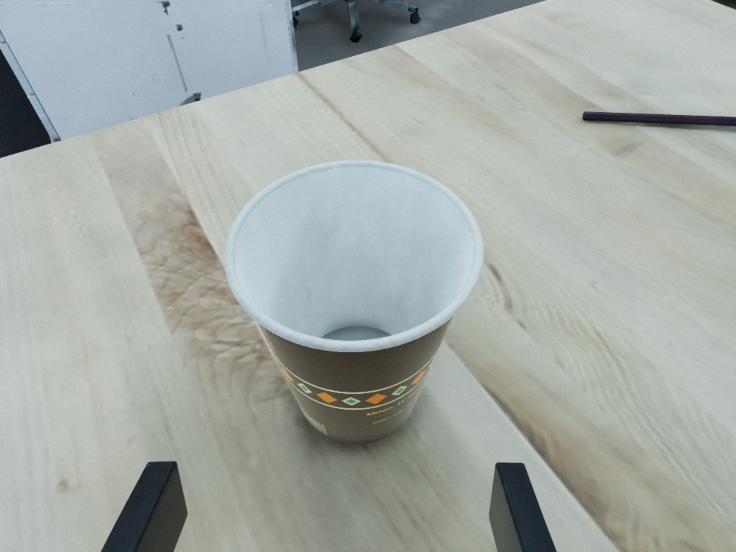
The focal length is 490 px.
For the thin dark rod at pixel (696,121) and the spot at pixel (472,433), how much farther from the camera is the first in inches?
6.2 inches
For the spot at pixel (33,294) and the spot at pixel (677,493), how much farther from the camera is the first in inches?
3.0 inches
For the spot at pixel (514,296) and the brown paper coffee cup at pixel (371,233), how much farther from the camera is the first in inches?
2.7 inches
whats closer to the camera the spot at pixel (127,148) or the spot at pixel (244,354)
the spot at pixel (244,354)
